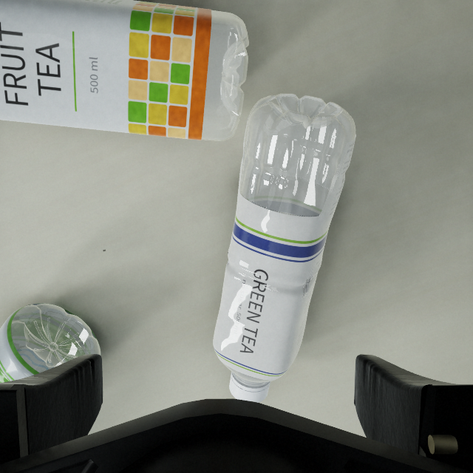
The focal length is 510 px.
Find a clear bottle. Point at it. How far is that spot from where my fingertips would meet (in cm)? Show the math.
Where the fingertips would meet: at (228, 382), depth ≈ 20.2 cm
Clear bottle: at (298, 136), depth ≈ 26.4 cm
Forward = object depth - fingertip depth = 26.4 - 20.2 = 6.2 cm
Right of the fingertips ≈ 3.6 cm
Down from the fingertips ≈ -11.0 cm
Distance = √(forward² + right² + down²) = √(6.2² + 3.6² + (-11.0)²) = 13.1 cm
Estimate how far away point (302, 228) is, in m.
0.290
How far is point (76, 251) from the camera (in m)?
0.359
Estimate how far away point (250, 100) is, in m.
0.315
